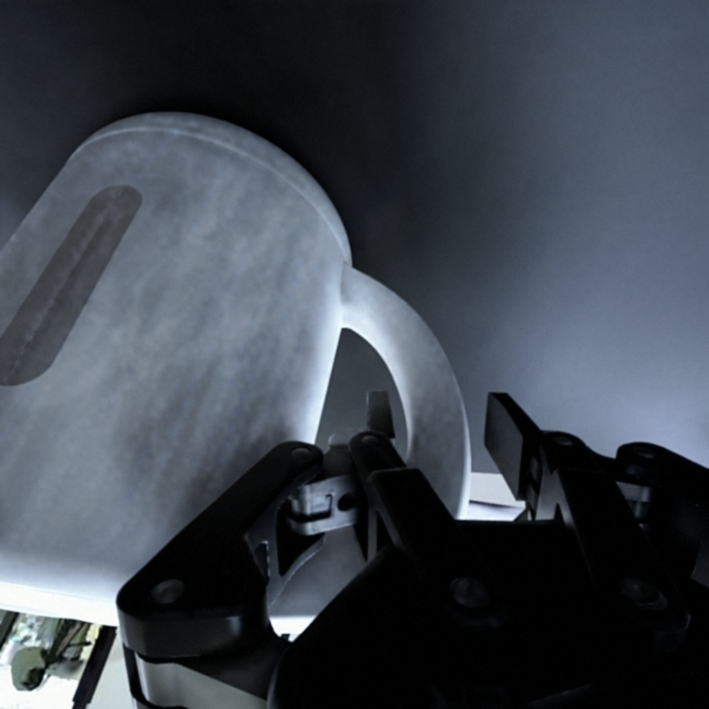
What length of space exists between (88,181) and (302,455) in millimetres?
113

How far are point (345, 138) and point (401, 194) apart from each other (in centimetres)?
3.2

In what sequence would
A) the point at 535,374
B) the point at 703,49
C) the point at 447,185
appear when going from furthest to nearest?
the point at 535,374
the point at 447,185
the point at 703,49

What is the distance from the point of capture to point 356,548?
0.434ft

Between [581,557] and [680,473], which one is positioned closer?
[581,557]

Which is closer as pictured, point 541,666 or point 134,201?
point 541,666

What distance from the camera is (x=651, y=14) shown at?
129 millimetres

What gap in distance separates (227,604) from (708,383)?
0.292 meters

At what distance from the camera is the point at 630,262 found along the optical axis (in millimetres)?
201

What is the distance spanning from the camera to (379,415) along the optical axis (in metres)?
0.144

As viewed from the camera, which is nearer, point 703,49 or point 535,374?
point 703,49

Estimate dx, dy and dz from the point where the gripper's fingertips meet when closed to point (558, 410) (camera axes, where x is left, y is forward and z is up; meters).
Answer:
(-0.107, 0.140, -0.016)

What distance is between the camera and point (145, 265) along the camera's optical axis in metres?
0.129

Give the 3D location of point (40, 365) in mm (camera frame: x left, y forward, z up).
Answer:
(75, 109, -3)

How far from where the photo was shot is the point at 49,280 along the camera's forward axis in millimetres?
123

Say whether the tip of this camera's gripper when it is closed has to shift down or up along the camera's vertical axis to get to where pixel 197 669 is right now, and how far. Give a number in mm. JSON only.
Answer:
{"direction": "down", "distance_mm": 26}

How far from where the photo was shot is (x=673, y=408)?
288 mm

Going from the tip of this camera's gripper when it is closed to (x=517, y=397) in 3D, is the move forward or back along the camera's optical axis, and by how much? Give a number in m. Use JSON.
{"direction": "forward", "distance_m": 0.133}

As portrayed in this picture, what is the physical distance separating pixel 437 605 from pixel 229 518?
0.147ft

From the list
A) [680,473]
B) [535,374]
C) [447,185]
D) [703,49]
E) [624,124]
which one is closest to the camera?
[680,473]

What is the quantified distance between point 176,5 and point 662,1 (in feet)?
0.468

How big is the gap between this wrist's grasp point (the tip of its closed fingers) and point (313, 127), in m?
0.116

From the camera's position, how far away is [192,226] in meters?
0.140

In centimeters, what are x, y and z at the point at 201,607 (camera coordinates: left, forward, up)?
(2.3, 7.1, -3.9)

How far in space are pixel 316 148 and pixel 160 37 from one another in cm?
6.1

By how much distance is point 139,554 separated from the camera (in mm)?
100

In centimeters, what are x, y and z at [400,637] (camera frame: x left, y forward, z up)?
(-0.7, 6.8, -4.2)
